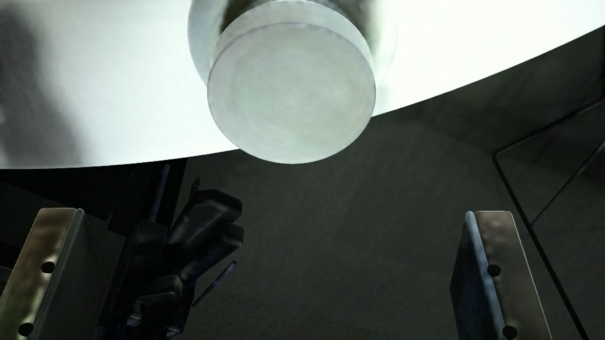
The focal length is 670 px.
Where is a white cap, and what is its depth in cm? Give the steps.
Pixel: (319, 79)
Edges: (207, 82), (375, 82)
Size in the image = 375 - 207 = 168 px
Actual size ≈ 3.8 cm
Distance = focal length * actual size / size in the image = 670 * 3.8 / 168 = 15.2 cm
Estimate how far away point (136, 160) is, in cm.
29.5
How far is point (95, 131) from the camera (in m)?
0.28
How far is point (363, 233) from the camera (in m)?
1.83
